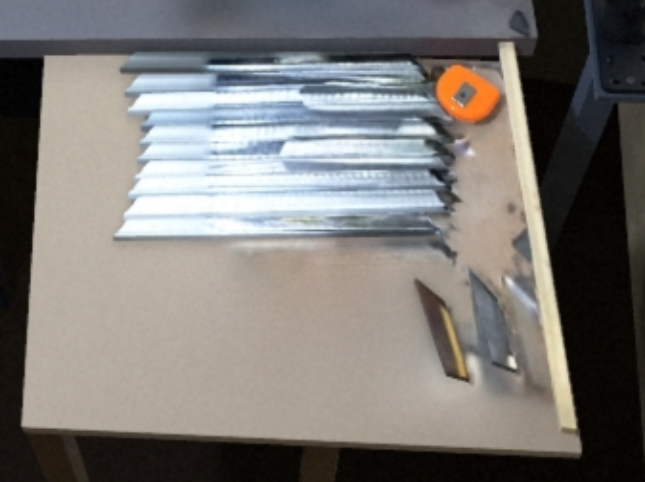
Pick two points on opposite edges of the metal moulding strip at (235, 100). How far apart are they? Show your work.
Real size ≈ 37.8 cm
Edges: (132, 105), (428, 93)
Size in the image = √((428 - 132)² + (105 - 93)²) = 296 px
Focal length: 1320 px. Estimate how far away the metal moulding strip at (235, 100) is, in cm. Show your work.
Depth = focal length · real size / size in the image = 1320 · 37.8 / 296 = 168.6 cm
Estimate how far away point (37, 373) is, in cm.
149.9
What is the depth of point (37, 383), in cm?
149.2
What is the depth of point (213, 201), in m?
1.60
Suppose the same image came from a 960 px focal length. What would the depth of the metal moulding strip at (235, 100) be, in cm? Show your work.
Depth = focal length · real size / size in the image = 960 · 37.8 / 296 = 122.6 cm
